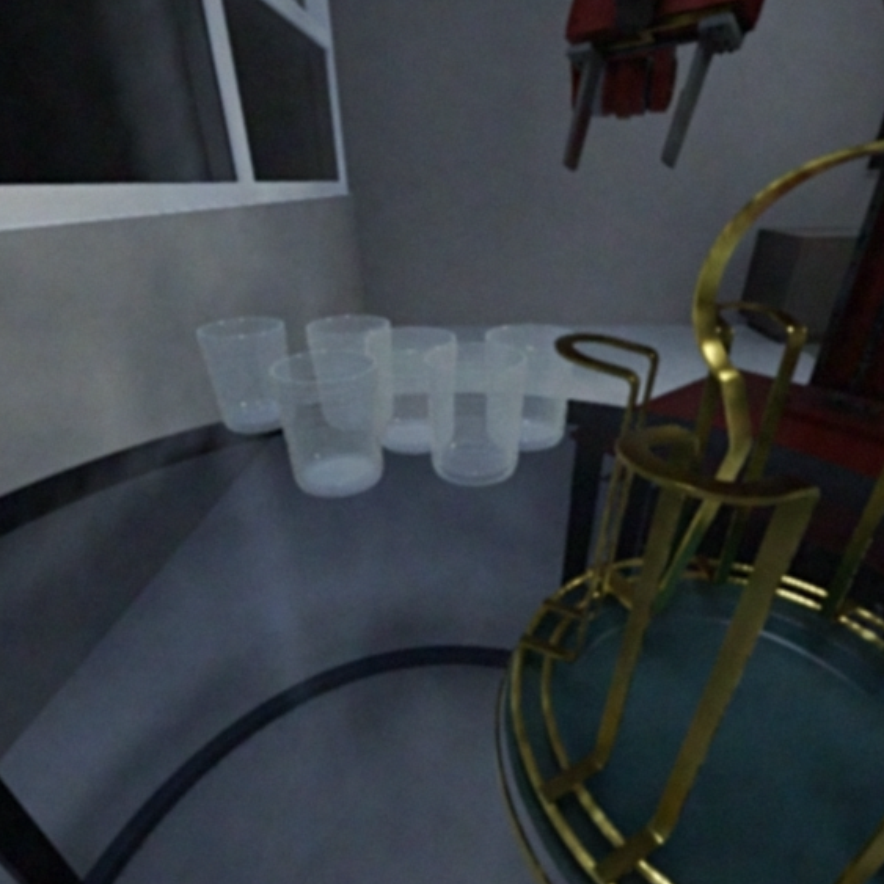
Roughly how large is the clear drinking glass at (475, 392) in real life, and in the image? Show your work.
True size ~ 12.0 cm
Edge pixels: (475, 342), (475, 486)
Size in the image = 486 - 342 = 144 px
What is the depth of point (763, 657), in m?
0.250
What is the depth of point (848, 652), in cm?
24.0
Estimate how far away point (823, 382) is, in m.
0.931
